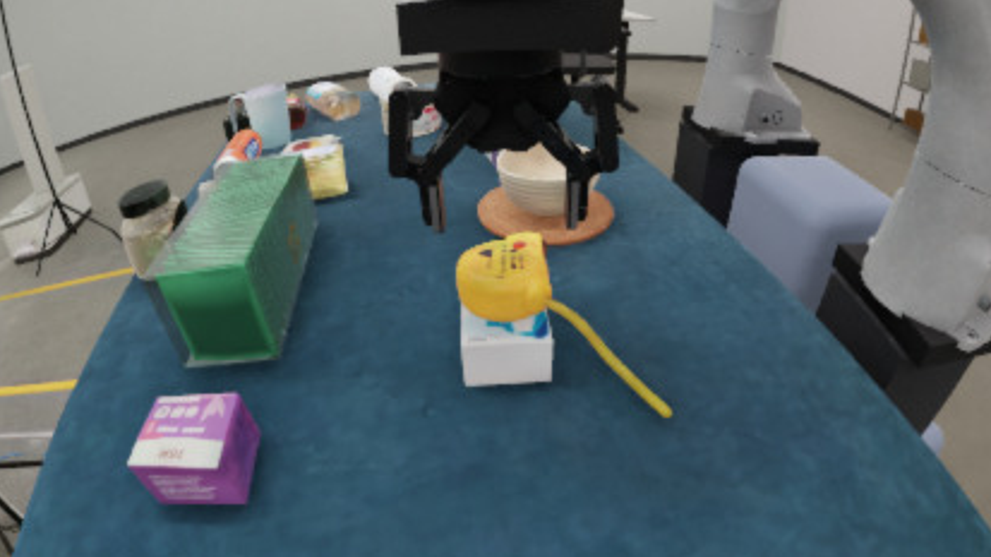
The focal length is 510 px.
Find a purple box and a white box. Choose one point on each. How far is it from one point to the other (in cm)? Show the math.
Purple box: at (181, 452), depth ≈ 26.3 cm
White box: at (497, 358), depth ≈ 35.7 cm
Gap across the image ≈ 20.2 cm
Depth gap = 35.7 - 26.3 = 9.4 cm
Straight-line distance = √(gap across the image² + depth gap²) = √(20.2² + 9.4²) = 22.3 cm
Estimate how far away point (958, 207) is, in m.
0.32
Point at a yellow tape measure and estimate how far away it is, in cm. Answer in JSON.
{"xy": [488, 274], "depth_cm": 35.1}
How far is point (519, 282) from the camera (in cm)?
34.7
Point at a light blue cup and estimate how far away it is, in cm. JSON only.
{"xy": [260, 109], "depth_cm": 75.9}
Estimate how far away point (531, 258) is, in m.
0.36
